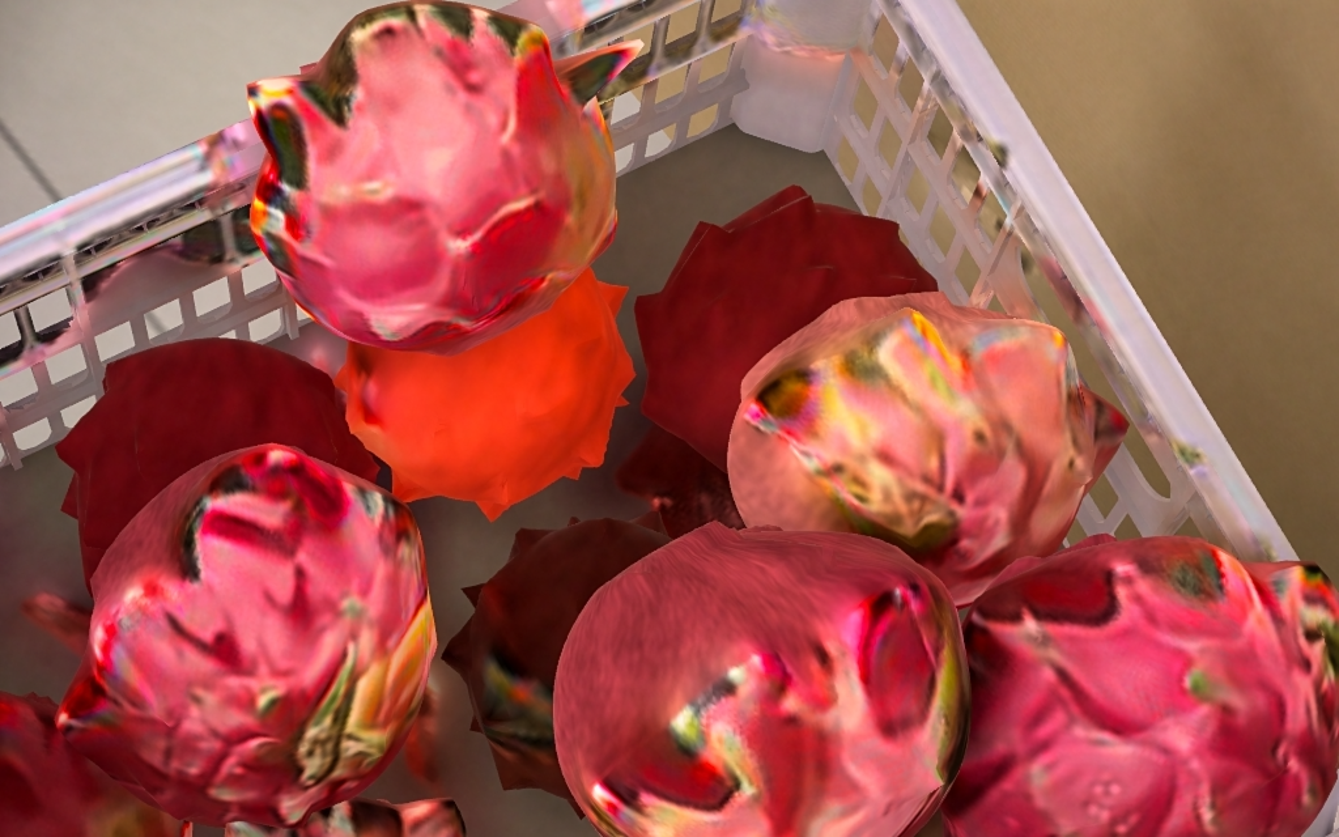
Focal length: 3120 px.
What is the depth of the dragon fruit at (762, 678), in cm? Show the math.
Real size ≈ 10.7 cm
Endpoints: (556, 678), (969, 678)
Size in the image = 969 - 556 = 413 px
Distance from the camera = focal length × real size / size in the image = 3120 × 10.7 / 413 = 80.8 cm
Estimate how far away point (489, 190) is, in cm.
82.4
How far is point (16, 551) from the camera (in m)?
0.957
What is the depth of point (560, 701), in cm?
80.7
